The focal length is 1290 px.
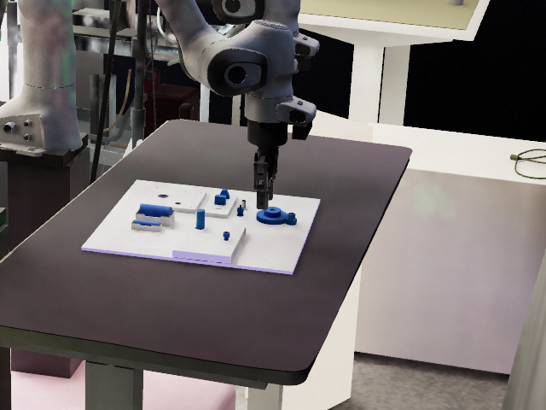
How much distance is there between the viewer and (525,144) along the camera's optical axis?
383.2 cm

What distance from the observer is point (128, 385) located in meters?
1.999

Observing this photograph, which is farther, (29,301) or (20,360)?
(20,360)

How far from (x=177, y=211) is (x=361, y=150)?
2.015ft

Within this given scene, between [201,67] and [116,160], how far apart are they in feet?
5.903

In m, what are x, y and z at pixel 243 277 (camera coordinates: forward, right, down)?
(2.234, -0.051, 0.125)

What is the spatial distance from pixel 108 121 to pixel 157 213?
1.807 metres

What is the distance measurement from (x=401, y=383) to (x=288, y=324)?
168.9 centimetres

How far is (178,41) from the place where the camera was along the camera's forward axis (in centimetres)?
236.2

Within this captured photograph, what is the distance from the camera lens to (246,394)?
11.661ft

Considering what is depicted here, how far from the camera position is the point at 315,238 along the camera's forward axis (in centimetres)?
242.3

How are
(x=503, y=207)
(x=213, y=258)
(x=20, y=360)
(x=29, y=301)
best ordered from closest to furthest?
(x=29, y=301) < (x=213, y=258) < (x=20, y=360) < (x=503, y=207)

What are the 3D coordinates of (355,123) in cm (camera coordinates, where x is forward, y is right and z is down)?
(333.9, 21.3, -21.1)

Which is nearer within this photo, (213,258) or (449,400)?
(213,258)

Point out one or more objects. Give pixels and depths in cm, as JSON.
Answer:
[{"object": "large blue round gear", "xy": [268, 219], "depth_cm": 245.7}, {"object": "large blue cylinder", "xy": [149, 212], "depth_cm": 242.1}]

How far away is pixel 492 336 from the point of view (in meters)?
3.678

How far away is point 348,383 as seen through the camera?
3566mm

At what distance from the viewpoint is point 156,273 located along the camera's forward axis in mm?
2228
